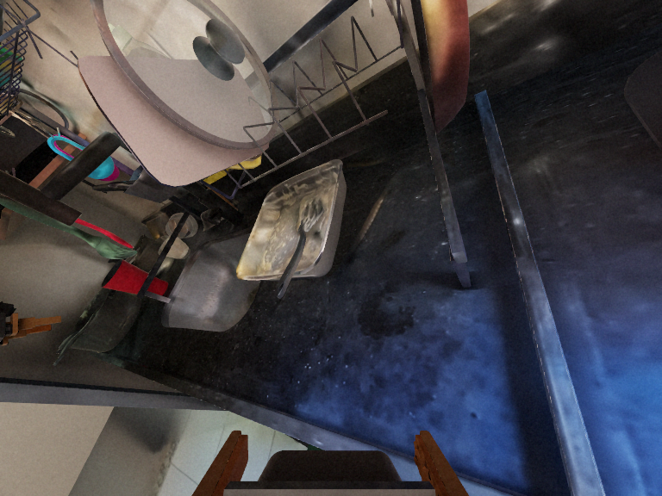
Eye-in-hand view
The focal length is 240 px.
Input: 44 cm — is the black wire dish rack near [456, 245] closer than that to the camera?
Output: Yep
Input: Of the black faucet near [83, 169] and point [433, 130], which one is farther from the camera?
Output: The black faucet near [83, 169]
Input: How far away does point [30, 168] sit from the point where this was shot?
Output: Around 59.4 cm
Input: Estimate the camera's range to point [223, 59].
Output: Around 26.5 cm
